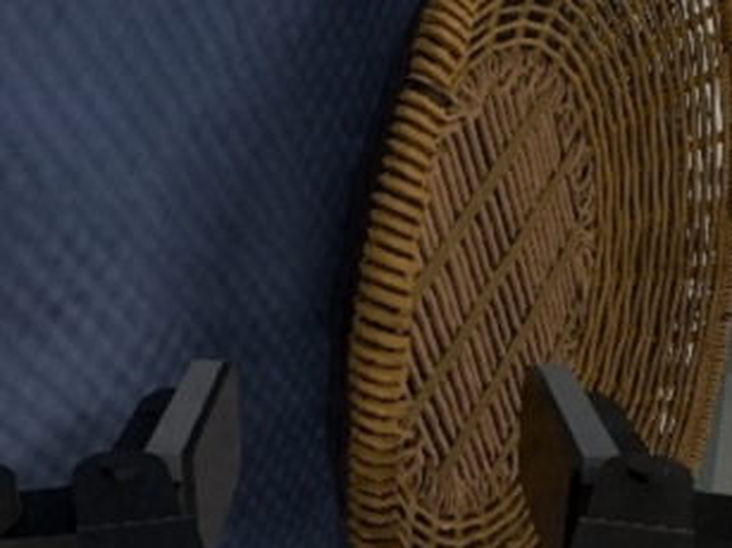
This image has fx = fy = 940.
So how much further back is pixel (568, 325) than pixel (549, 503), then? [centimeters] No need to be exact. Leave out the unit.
21
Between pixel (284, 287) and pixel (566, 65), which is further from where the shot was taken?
pixel (566, 65)
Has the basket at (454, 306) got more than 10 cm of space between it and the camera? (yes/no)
Yes
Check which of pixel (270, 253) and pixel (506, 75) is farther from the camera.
pixel (506, 75)
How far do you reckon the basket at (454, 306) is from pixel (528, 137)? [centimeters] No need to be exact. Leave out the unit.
6
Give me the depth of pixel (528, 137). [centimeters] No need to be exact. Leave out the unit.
29
